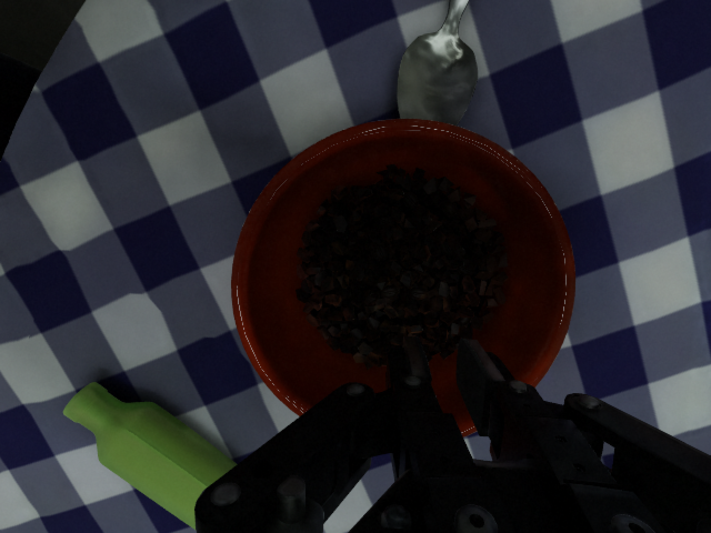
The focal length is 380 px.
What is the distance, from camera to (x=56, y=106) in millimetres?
224

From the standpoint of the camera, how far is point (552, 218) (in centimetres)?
17.2

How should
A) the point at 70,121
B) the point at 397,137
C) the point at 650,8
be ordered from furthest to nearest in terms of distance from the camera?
the point at 70,121 → the point at 650,8 → the point at 397,137

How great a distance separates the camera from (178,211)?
9.26 inches

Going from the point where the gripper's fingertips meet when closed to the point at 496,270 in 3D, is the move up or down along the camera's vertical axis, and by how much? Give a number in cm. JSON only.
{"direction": "up", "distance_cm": 3.8}

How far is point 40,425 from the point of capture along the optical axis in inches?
10.74

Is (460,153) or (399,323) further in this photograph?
(399,323)

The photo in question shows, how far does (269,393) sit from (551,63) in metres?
0.263

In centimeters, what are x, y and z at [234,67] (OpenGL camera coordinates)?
(-6.8, 11.2, -21.6)

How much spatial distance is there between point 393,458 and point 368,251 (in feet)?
0.414

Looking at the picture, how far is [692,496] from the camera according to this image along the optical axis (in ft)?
0.285

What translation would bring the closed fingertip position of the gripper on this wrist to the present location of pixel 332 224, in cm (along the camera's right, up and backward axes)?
(-4.8, 6.4, -5.0)

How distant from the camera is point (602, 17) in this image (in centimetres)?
20.4

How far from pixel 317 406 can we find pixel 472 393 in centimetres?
6.6

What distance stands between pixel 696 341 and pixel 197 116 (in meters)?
0.335

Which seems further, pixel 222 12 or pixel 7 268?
pixel 7 268

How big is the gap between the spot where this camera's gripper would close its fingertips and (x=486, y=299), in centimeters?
7.7

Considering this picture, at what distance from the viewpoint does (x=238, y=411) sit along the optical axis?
0.264m

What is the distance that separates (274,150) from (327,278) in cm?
8.1

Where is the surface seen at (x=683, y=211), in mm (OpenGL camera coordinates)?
(192, 32, -224)

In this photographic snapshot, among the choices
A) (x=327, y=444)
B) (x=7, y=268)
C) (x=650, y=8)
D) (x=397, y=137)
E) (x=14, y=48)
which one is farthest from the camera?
(x=14, y=48)

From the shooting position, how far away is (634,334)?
0.792 feet

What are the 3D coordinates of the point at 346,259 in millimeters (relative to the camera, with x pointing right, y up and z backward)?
(-6, 4, -225)

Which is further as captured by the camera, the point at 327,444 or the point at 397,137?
the point at 397,137

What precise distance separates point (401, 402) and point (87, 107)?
243 millimetres

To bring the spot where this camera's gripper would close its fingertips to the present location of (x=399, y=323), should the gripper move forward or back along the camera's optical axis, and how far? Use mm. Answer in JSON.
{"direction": "forward", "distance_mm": 66}

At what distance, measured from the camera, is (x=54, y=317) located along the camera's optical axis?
0.832 feet
